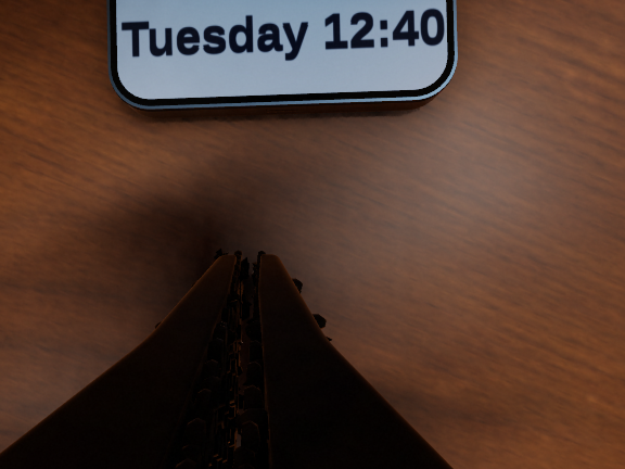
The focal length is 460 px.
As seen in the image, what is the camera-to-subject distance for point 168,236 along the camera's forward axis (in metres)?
0.11

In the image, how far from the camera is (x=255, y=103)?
0.10m

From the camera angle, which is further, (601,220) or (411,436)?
(601,220)

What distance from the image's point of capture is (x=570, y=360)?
111 mm

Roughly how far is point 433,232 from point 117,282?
0.07 m

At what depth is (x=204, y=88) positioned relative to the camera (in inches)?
3.87

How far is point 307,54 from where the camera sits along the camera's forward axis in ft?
0.33

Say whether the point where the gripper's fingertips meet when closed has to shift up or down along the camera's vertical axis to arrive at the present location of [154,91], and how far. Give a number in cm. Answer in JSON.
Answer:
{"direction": "up", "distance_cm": 4.0}

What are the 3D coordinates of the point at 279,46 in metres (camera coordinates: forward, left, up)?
(0.099, 0.007, 0.041)

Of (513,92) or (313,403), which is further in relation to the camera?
(513,92)

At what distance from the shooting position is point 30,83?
4.14 inches

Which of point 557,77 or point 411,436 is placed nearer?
point 411,436

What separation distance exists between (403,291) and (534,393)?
38mm

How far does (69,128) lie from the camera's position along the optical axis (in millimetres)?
106

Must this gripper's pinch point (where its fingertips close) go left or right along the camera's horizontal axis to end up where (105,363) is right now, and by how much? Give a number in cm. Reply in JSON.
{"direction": "left", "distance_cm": 3.7}

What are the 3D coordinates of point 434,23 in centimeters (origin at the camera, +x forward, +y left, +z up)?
(10.1, -2.6, 4.5)

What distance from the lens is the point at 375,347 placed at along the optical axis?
0.11 m

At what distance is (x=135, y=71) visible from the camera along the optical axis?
9.8cm

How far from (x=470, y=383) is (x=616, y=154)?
62 mm

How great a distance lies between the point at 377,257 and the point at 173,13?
2.79 inches

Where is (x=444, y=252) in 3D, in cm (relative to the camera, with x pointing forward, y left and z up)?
(11.0, -3.0, -0.4)

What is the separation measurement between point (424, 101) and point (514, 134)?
2.4 centimetres

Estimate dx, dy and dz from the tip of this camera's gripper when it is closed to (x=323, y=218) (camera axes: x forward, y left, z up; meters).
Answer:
(0.019, -0.015, 0.013)

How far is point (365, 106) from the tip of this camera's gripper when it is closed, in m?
0.05

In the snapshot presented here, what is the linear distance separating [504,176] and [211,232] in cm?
6.9
